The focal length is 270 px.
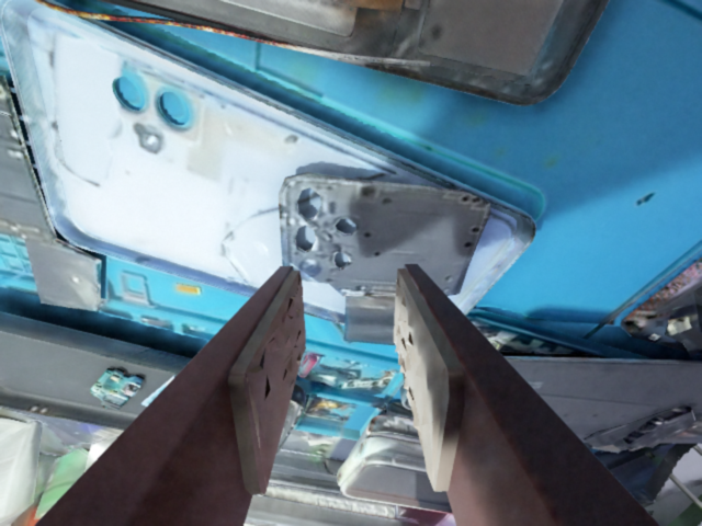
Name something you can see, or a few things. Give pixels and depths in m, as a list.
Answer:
- dark grey plate (410, 220): 0.094 m

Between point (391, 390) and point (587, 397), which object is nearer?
point (587, 397)

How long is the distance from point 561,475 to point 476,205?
8.2 centimetres

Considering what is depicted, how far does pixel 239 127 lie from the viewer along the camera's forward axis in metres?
0.083

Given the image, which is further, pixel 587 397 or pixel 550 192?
pixel 587 397

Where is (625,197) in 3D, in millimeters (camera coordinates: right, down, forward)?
(97, -23, 95)

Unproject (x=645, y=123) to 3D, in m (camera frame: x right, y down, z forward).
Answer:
(0.090, -0.043, 0.081)

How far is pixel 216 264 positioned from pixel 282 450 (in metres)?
0.193

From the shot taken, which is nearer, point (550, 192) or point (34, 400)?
point (550, 192)

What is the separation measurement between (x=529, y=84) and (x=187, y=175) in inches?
4.21

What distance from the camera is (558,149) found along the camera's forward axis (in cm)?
8.6

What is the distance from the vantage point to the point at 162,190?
0.095 m

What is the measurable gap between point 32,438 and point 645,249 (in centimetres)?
39.9

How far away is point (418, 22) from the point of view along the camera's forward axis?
64 millimetres

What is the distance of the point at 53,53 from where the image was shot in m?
0.074

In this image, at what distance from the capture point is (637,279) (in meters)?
0.115

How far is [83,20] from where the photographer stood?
0.213 feet

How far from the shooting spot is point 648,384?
0.401 feet
